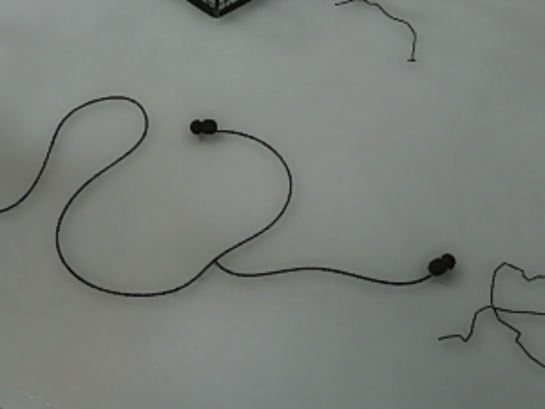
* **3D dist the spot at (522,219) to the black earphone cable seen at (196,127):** 22.5 cm
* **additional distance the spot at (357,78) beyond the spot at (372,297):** 14.6 cm
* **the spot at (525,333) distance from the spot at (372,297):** 9.3 cm
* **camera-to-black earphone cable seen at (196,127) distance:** 89.4 cm
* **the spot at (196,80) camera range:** 94.3 cm
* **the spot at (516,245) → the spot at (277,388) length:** 19.1 cm
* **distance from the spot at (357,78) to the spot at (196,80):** 11.6 cm
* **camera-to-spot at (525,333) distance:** 78.9 cm
